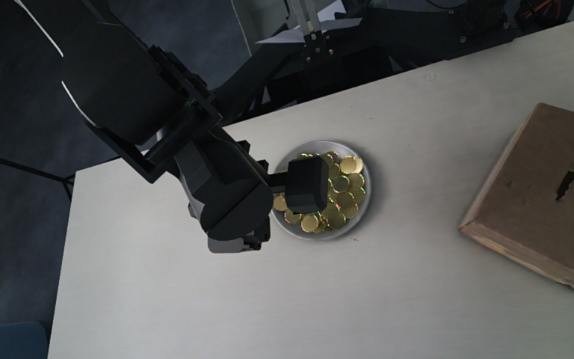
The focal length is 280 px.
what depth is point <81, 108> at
Roughly 19.2 cm.

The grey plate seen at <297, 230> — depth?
Roughly 53.1 cm.

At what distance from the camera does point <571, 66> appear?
Roughly 47.7 cm.

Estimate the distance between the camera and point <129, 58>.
Roughly 19.2 cm.

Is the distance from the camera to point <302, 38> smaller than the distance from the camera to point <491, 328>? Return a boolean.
False

